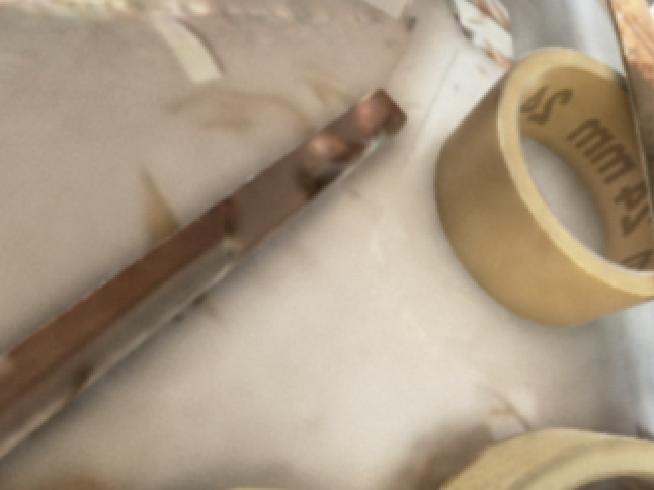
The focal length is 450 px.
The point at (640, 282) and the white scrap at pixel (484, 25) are 15.3 cm apart.
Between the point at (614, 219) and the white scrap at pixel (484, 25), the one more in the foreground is the point at (614, 219).
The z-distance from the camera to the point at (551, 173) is 22.7 cm.
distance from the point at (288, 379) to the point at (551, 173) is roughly 16.7 cm
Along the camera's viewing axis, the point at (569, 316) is 17.2 cm out.
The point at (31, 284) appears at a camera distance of 12.2 cm.
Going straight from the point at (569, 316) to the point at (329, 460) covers 10.9 cm.
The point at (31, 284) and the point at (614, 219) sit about 23.5 cm from each other.
